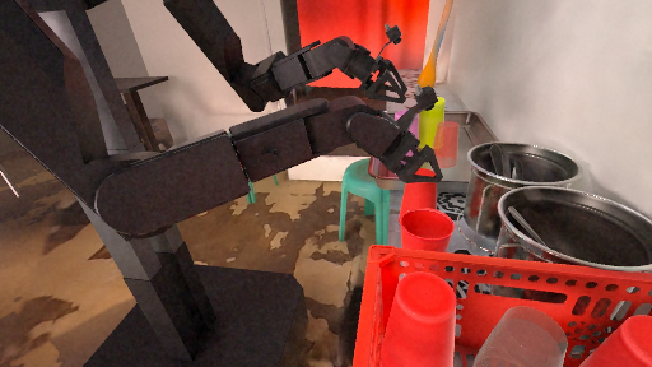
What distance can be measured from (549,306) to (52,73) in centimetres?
57.4

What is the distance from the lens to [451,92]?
140.6cm

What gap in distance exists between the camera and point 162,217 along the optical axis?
355 mm

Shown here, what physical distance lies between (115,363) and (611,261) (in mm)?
1230

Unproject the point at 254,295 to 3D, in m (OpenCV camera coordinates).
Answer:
(-0.266, 0.412, 1.093)

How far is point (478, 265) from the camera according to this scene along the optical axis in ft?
1.000

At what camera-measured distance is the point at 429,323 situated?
0.247 meters

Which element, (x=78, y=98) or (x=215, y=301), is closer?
(x=78, y=98)

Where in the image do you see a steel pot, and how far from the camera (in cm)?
(485, 207), 48.9 cm

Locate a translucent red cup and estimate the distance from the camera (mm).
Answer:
(446, 145), 749 mm

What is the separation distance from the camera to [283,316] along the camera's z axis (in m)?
1.006

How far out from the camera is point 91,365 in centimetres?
91.0

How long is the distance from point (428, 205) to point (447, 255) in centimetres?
23.7

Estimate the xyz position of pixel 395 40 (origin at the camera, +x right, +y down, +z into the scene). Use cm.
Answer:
(14.7, -30.3, 62.5)

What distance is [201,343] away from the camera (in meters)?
0.944

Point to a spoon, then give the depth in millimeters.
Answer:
(499, 166), 542 millimeters

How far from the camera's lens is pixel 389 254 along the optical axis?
1.075 feet

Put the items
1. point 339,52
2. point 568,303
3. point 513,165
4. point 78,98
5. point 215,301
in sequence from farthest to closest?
1. point 215,301
2. point 339,52
3. point 513,165
4. point 78,98
5. point 568,303

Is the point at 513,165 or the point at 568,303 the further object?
the point at 513,165

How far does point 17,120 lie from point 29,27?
9.7 cm
